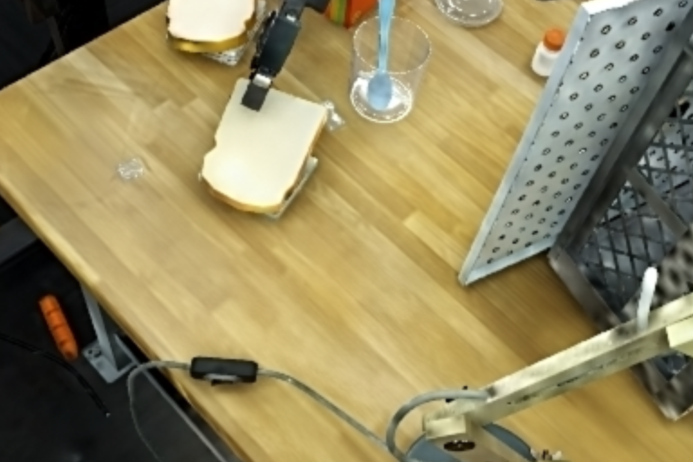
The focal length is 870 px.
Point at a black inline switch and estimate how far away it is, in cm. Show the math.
Location: (226, 370)
Opposite edges: (189, 369), (255, 374)
Apparent size = sqrt((255 - 189)^2 + (374 - 369)^2) = 66 px
Physical size: about 6.2 cm
Depth = focal length * physical size / apparent size = 870 * 6.2 / 66 = 81.7 cm
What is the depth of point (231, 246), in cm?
92.2
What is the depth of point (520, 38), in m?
1.152
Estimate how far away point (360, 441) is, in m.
0.823
